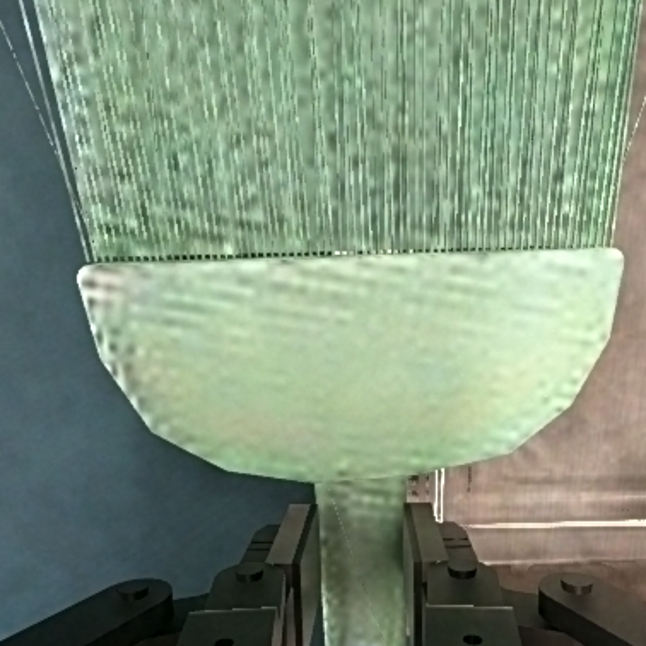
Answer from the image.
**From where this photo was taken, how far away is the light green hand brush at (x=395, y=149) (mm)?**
137 millimeters

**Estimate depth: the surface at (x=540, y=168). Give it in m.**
0.135 meters

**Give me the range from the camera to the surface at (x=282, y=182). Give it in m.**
0.139 meters

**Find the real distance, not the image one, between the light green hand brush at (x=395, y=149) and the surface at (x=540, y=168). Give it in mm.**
30 millimeters

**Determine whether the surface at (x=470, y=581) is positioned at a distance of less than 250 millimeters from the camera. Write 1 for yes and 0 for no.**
1

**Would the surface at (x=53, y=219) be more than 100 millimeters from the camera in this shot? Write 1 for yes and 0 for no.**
1

